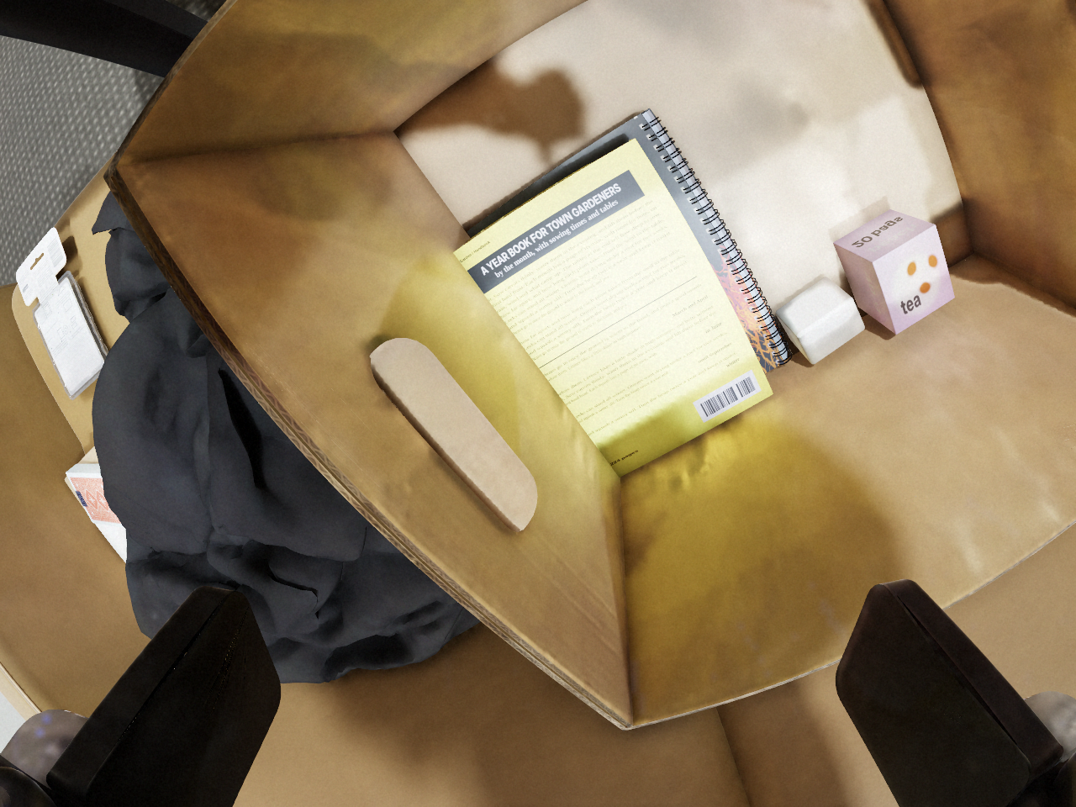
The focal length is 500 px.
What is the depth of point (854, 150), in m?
0.289
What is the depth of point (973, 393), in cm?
22.7
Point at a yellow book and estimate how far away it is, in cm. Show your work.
Position in the image: (572, 308)
Opposite edges: (536, 365), (708, 262)
Apparent span = √((708 − 536)² + (365 − 262)²) = 200 px
Actual span ≈ 13.7 cm
Distance from the camera = focal length × actual span / apparent span = 500 × 13.7 / 200 = 34.2 cm
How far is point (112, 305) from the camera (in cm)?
37.6
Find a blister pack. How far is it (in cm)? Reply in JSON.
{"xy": [71, 329], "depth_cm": 35.9}
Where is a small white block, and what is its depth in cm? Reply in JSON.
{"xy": [822, 316], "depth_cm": 31.4}
